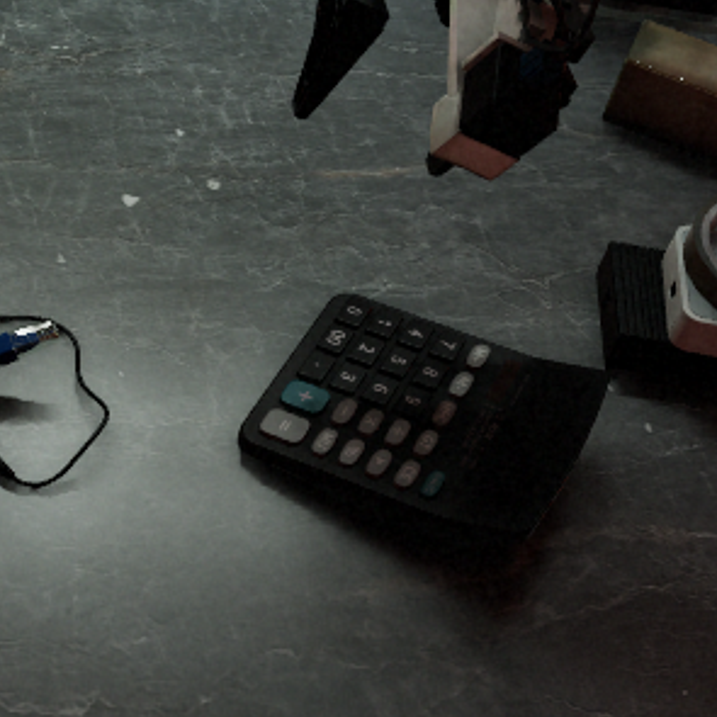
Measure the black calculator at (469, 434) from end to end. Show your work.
Physical size ≈ 14.8 cm
Endpoints: (295, 347), (563, 481)
Size in pixels = √((563 - 295)² + (481 - 347)²) = 300 px
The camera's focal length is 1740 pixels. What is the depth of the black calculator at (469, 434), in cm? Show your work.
Distance from the camera = focal length × physical size / size in pixels = 1740 × 14.8 / 300 = 85.8 cm
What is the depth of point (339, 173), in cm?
96.0
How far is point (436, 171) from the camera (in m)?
0.81
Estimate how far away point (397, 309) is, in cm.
87.2
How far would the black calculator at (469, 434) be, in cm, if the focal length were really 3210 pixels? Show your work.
Distance from the camera = focal length × physical size / size in pixels = 3210 × 14.8 / 300 = 158.4 cm
